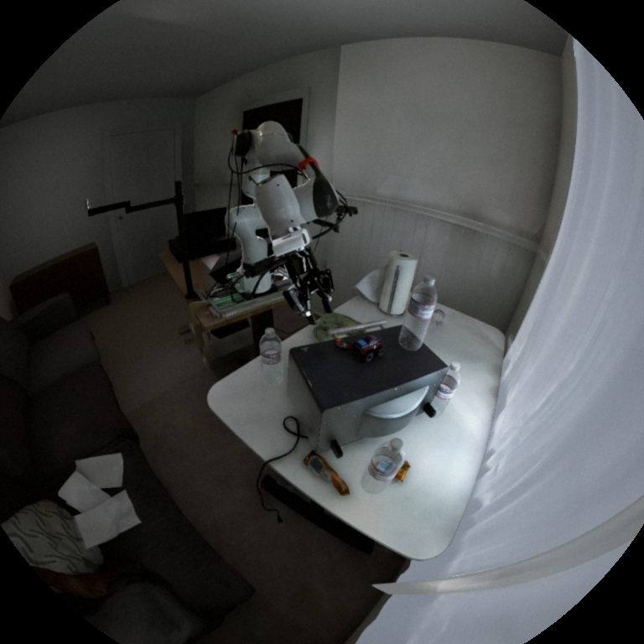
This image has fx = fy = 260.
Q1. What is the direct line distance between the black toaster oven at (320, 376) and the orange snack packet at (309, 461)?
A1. They're about 218 mm apart.

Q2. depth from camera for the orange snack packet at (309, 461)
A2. I'd say 566 mm.

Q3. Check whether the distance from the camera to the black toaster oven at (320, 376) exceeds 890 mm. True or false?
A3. false

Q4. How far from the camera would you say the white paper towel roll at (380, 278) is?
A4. 1221 mm, roughly.

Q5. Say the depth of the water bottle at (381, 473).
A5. It's roughly 444 mm from the lens.

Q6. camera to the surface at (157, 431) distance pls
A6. 1306 mm, roughly.

